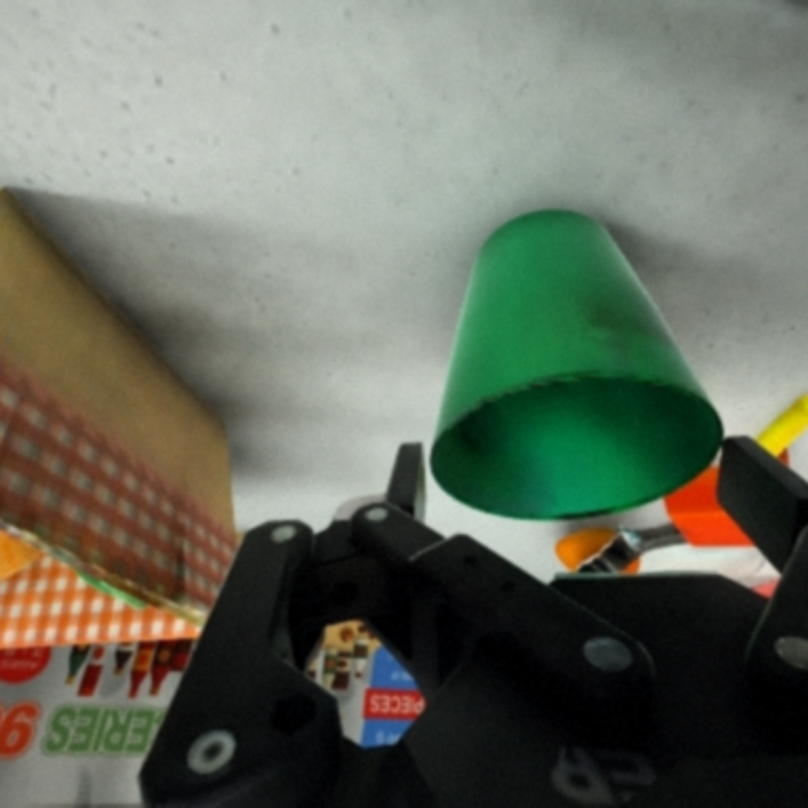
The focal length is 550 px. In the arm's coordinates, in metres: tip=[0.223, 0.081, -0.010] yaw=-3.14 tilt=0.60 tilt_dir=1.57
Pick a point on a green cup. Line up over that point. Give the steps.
Green cup: at (539, 400)
Where the gripper would land: (540, 304)
Gap right in the picture ≈ -0.003 m
Gap up in the picture ≈ -0.016 m
Picture right, in the arm's axes = (cos(yaw), sin(yaw)) = (cos(-3.14), sin(-3.14)) = (-1.000, -0.002)
Picture up, in the arm's axes = (-sin(yaw), cos(yaw)) = (0.002, -1.000)
Move = gap right × picture right + gap up × picture up = -0.003 × (-1.000, -0.002) + (-0.016) × (0.002, -1.000) = (0.003, 0.016) m
New position = tip + move = (0.223, 0.081) + (0.003, 0.016) = (0.226, 0.097) m
Distance to move = √(0.003² + 0.016²) = 0.016 m
Already lined up (within 0.02 m)? 0.016 < 0.02, so yes
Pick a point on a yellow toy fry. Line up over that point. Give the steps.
Yellow toy fry: at (792, 423)
Where the gripper would land: (540, 304)
Gap right in the picture ≈ 0.133 m
Gap up in the picture ≈ -0.084 m
Picture right, in the arm's axes = (cos(yaw), sin(yaw)) = (cos(-3.14), sin(-3.14)) = (-1.000, -0.002)
Picture up, in the arm's axes = (-sin(yaw), cos(yaw)) = (0.002, -1.000)
Move = gap right × picture right + gap up × picture up = 0.133 × (-1.000, -0.002) + (-0.084) × (0.002, -1.000) = (-0.133, 0.084) m
New position = tip + move = (0.223, 0.081) + (-0.133, 0.084) = (0.090, 0.165) m
Distance to move = √((-0.133)² + 0.084²) = 0.157 m
Already lined up (within 0.02 m)? 0.157 ≥ 0.02, so no
